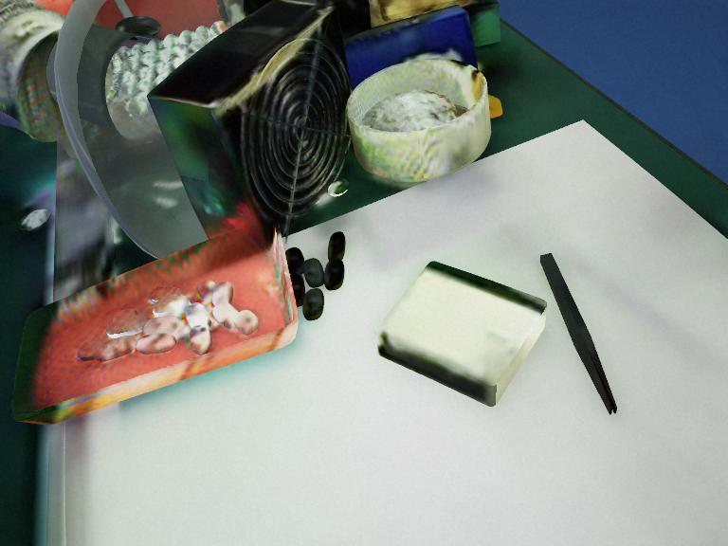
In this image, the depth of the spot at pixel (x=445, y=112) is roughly 39.0 centimeters.
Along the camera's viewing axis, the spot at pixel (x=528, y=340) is 28.1 centimeters out.
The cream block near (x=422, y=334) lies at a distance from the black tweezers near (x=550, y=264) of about 7.9 centimeters.
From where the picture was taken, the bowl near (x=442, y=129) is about 36.6 centimeters away.
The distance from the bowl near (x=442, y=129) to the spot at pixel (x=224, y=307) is 16.2 centimeters.
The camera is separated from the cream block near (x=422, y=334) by 28.9 centimeters.
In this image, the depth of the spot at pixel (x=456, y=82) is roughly 42.1 centimeters.
